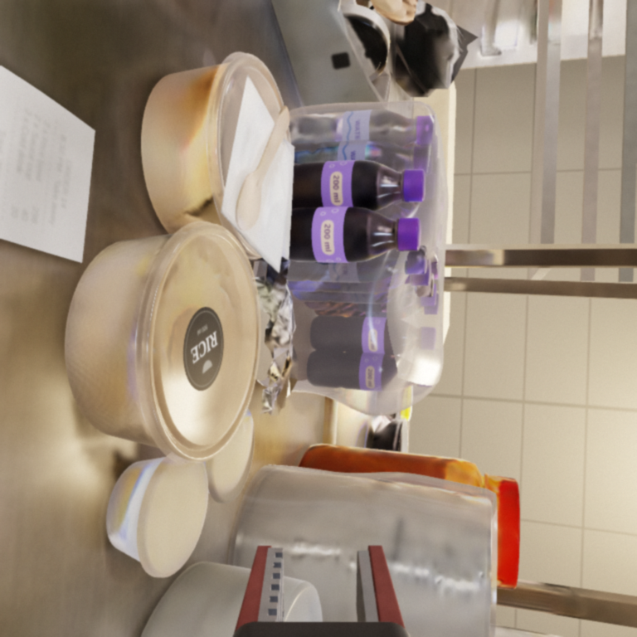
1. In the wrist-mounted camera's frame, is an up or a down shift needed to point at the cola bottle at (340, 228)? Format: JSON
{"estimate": "up"}
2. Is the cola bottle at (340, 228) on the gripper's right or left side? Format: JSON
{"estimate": "right"}
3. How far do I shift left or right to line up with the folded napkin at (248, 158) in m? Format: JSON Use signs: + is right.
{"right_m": -0.048}
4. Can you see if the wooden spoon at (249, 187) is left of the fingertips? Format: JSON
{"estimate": true}
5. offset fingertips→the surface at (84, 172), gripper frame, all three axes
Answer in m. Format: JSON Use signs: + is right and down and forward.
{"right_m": -0.130, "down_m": -0.114, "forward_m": 0.183}
